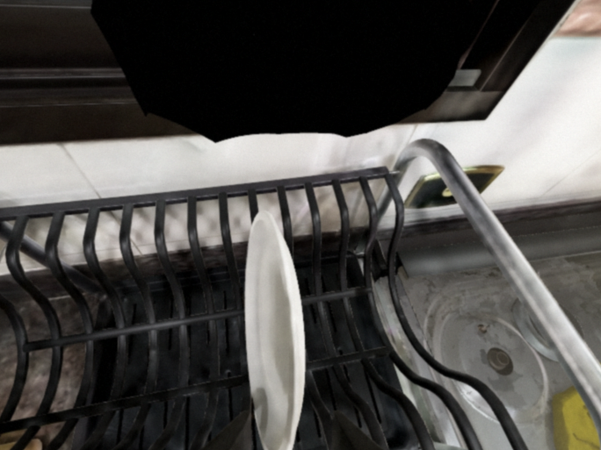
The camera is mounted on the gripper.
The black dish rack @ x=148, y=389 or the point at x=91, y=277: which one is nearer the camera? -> The black dish rack @ x=148, y=389 is the nearer one.
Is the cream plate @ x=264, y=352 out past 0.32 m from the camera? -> No.
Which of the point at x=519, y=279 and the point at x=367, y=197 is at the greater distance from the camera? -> the point at x=367, y=197
